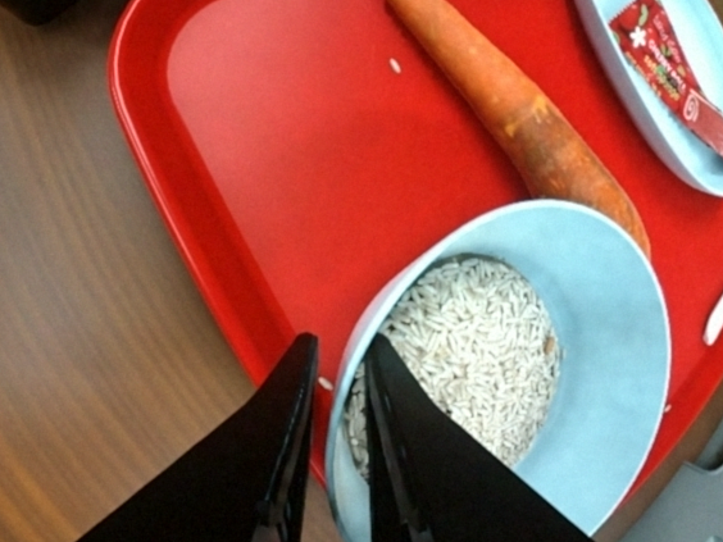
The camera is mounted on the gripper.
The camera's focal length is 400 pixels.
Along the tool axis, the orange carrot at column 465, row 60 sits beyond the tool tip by 7 centimeters.
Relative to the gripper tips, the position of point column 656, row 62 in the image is higher.
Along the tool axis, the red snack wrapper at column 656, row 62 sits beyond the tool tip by 12 centimeters.
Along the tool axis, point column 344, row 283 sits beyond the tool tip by 3 centimeters.
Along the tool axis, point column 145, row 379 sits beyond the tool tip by 1 centimeter.
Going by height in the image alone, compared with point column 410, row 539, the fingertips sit higher.
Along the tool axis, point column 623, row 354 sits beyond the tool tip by 1 centimeter.
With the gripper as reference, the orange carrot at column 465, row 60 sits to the right.
